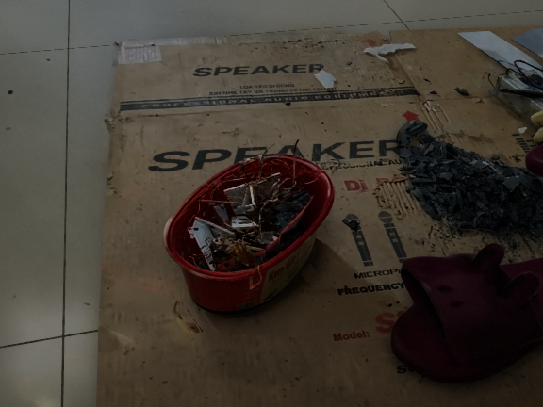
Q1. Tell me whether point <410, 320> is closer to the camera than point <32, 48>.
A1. Yep

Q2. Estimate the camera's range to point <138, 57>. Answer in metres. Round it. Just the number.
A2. 1.03

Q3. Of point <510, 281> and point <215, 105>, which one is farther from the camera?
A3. point <215, 105>

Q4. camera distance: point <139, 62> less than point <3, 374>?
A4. Nope

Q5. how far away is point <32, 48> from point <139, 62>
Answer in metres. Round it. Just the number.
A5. 0.19

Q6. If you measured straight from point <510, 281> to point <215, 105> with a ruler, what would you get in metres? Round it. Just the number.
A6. 0.51

